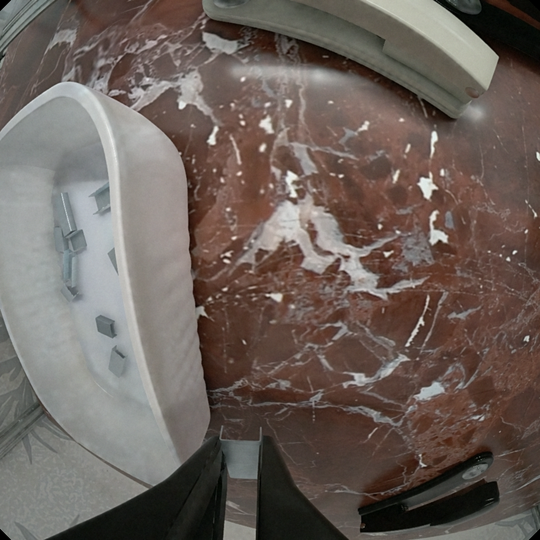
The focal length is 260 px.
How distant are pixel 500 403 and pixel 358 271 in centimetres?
16.5

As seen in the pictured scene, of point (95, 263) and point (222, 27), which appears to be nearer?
point (222, 27)

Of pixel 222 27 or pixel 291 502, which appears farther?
pixel 222 27

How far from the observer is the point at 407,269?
11.5cm

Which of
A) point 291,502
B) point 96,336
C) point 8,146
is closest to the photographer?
point 291,502

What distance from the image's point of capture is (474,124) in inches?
3.36

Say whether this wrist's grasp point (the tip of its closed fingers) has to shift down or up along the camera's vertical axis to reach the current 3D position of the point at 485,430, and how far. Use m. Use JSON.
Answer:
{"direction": "down", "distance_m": 0.068}

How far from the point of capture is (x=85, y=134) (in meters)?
0.115

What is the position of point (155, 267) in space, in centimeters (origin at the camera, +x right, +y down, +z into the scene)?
(-4.1, -0.1, 8.7)

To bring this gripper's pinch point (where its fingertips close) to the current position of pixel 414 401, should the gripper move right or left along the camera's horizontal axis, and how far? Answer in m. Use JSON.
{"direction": "right", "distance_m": 0.103}

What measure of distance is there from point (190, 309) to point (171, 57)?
146 mm

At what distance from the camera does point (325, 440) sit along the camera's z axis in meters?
0.160

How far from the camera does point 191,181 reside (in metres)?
0.127

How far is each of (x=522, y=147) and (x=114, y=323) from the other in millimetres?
289

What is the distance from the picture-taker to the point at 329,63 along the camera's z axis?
9.4 centimetres

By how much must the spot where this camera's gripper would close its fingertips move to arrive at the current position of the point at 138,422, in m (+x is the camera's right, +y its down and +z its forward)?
(-0.109, 0.072, 0.106)

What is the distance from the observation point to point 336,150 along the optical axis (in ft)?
0.352

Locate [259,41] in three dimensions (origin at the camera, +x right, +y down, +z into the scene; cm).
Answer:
(-0.5, -11.8, 9.7)

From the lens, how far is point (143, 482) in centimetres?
28.6

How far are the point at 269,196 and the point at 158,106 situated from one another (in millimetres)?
86

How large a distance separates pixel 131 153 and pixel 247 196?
0.065 metres

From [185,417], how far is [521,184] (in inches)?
8.52

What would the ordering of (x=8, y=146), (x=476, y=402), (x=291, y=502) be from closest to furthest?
(x=291, y=502) → (x=8, y=146) → (x=476, y=402)

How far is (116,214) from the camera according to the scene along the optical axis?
6.5 centimetres

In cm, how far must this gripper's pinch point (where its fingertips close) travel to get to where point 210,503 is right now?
2.4

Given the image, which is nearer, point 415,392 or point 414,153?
point 414,153

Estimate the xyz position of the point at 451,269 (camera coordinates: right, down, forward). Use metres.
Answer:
(0.093, 0.000, 0.109)
